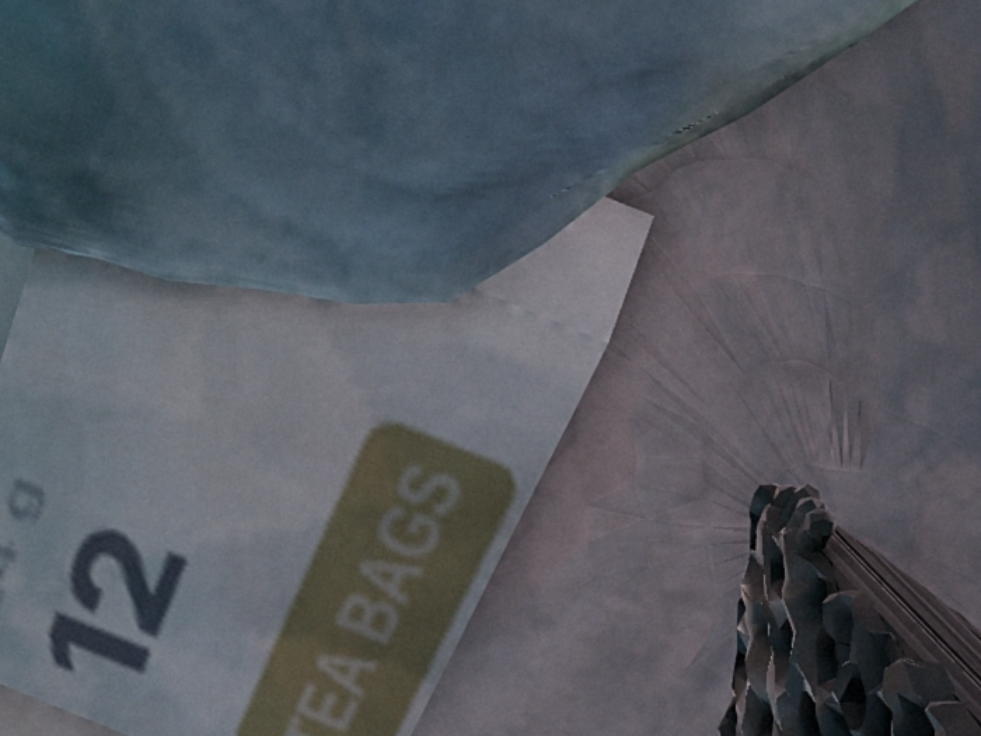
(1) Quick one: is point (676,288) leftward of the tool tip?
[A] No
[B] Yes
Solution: A
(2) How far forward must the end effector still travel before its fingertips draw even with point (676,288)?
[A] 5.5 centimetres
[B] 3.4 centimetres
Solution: B
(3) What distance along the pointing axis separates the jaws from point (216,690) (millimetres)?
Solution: 12 millimetres.
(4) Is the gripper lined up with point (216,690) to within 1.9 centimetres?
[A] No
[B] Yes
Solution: A
